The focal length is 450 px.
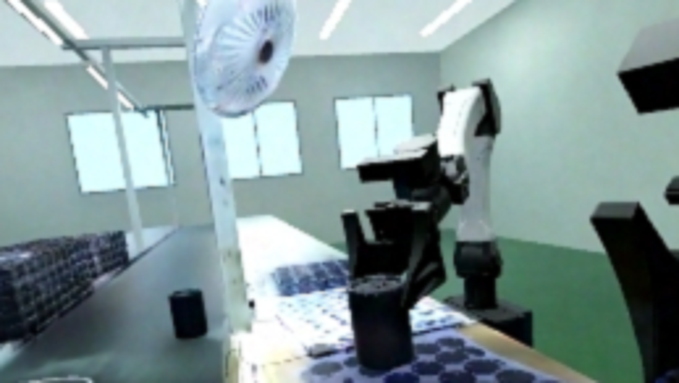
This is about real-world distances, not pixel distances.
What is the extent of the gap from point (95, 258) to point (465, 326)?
1501 mm

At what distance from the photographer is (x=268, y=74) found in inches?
24.99

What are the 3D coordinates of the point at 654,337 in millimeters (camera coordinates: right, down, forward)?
(153, 72, 210)

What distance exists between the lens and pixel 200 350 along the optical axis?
2.791ft

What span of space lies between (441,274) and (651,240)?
0.338 meters

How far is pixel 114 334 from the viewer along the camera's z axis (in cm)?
101.4

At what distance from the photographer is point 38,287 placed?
1084mm

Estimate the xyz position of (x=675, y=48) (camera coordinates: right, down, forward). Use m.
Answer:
(0.128, -0.052, 0.185)

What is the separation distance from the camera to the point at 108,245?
6.227ft

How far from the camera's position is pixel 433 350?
64.9cm

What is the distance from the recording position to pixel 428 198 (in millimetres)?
607

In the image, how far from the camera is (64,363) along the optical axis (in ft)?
2.772

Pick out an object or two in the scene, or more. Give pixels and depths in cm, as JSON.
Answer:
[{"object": "large white fan", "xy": [234, 14], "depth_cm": 53.5}, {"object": "grey frame post", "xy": [224, 208], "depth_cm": 83.8}]
